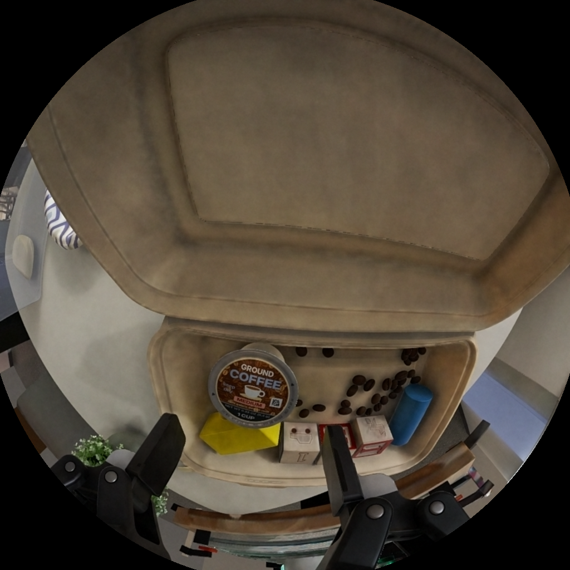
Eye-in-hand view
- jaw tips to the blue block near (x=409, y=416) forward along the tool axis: 4.2 cm.
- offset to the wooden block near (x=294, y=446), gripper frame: 2.4 cm right / 6.7 cm down / 3.8 cm forward.
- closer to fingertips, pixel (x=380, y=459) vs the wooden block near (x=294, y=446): The wooden block near (x=294, y=446).
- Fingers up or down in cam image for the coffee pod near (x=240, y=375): Up.
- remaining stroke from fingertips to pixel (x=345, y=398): 6.4 cm.
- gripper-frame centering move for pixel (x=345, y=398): 6.7 cm right / 3.9 cm down.
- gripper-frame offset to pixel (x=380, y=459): 11.1 cm right / 11.5 cm down / 4.0 cm forward.
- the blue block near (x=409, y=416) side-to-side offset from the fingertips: 12.4 cm right.
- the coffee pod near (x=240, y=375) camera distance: 9.7 cm.
